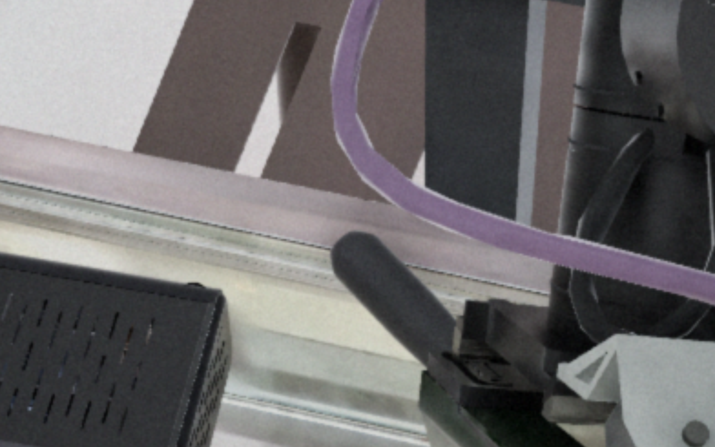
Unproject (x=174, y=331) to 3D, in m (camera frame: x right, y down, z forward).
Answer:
(-0.059, 0.035, 0.735)

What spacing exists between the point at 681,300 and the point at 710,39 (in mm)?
96

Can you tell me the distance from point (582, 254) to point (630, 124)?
4.62 inches

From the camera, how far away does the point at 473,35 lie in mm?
926

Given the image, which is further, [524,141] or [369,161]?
[524,141]

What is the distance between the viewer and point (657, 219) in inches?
21.60

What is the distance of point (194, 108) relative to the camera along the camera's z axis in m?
1.23

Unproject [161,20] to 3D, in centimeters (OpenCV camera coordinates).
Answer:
(-15.8, -16.3, 184.1)

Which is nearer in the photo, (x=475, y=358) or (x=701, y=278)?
(x=701, y=278)

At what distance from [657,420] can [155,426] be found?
0.869 ft

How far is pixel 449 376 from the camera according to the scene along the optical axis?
590 mm

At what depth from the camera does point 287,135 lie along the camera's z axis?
48.02 inches

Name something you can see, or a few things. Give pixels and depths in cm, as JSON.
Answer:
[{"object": "black screwdriver", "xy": [396, 303], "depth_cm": 77.1}]

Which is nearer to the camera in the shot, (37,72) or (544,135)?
(544,135)

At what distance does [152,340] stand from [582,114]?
0.712 feet

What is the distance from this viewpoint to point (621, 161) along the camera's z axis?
0.54 m

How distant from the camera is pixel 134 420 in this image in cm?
71.5

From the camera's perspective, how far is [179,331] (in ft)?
2.41
